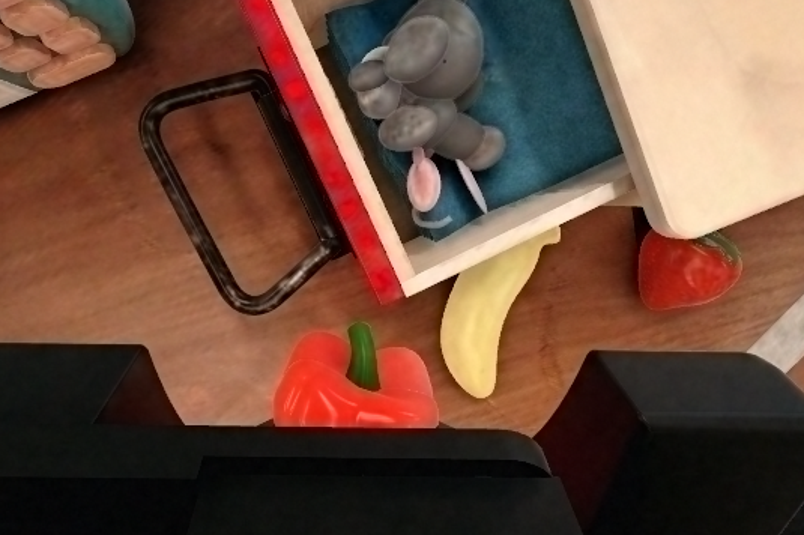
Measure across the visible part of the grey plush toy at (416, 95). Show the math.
Real size: about 4.6 cm
Edge pixels: (360, 108), (483, 81)
Size in the image = sqrt((483 - 360)^2 + (108 - 81)^2) = 126 px
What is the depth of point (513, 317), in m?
0.251
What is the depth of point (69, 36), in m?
0.186
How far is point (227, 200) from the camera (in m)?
0.244
